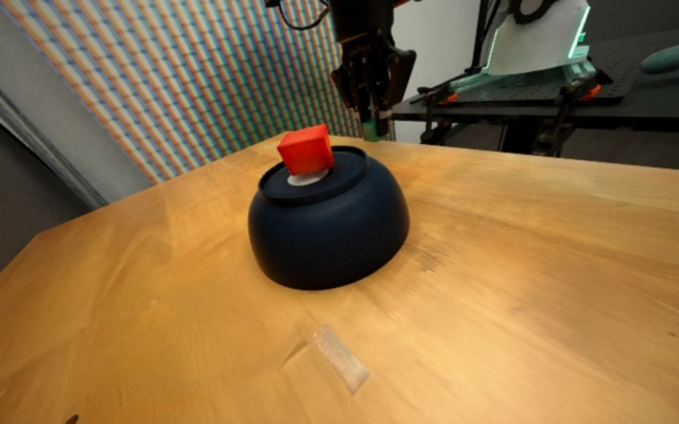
- camera depth of the black bowl near column 288, row 234: 146 mm.
- camera depth of the green block near column 372, row 136: 314 mm.
- camera depth of the point at column 363, row 208: 148 mm.
- camera depth of the red block near column 294, row 153: 159 mm.
- camera depth of the point at column 648, row 48: 465 mm.
- camera depth of the point at column 317, row 33: 831 mm.
- distance the black bowl near column 288, row 234 to the green block near column 372, row 136: 235 mm.
- depth at the point at column 532, row 59: 409 mm.
